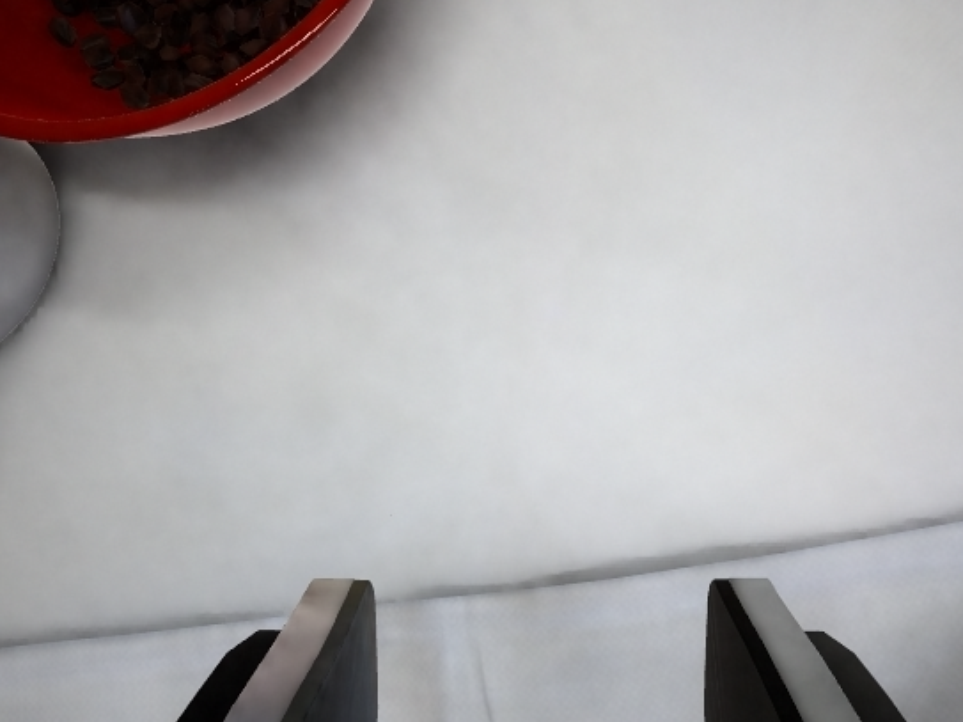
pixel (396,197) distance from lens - 25.2 cm
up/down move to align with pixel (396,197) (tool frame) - up by 5.7 cm
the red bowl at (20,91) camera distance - 24.1 cm
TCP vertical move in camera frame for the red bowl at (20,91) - up
